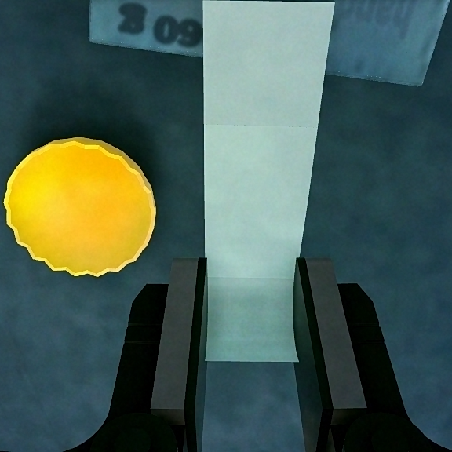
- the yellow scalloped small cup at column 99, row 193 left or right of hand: left
